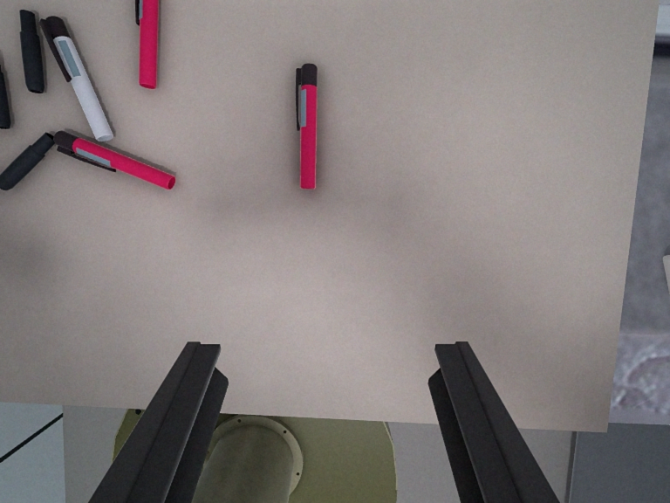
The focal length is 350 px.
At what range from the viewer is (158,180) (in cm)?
24.0

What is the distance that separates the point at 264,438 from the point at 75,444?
81.6 cm

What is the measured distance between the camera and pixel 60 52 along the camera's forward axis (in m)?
0.232

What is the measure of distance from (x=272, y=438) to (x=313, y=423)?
8.2cm

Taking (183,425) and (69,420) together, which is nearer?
(183,425)

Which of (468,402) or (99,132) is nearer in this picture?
(468,402)

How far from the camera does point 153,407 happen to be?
0.344 ft

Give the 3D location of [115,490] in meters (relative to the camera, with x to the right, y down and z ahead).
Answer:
(-0.053, 0.058, 0.085)

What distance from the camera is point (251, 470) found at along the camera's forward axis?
1.801 feet

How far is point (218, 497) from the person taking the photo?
0.491 meters

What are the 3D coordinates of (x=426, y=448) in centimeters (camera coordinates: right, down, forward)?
(27.6, 59.5, 106.0)

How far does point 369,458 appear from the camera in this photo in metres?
0.683

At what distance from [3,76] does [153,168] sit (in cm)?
11.9

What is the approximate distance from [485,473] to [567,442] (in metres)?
1.286

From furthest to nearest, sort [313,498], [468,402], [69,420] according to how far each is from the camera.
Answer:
[69,420] > [313,498] > [468,402]

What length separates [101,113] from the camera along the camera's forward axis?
0.239 metres

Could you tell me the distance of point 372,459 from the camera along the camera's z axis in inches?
26.90
